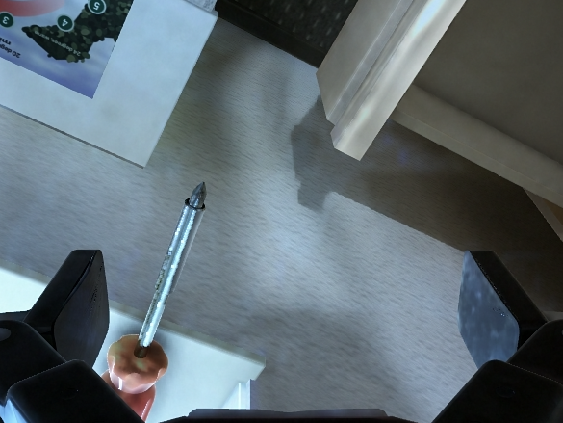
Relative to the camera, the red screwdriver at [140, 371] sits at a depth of 0.311m.
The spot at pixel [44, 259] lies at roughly 0.347m from the camera.
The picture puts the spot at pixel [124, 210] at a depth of 0.420m.
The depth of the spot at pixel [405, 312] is 0.499m.
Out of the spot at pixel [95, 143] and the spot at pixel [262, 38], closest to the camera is the spot at pixel [95, 143].
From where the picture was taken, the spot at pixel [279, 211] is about 0.528m away.
